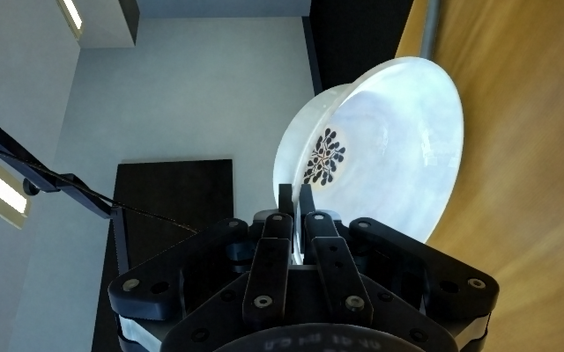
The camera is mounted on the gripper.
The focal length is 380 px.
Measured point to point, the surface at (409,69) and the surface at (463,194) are 0.118 metres apart.
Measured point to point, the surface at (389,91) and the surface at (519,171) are 0.088 metres apart.
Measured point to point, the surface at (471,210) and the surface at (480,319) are 0.164 metres apart.
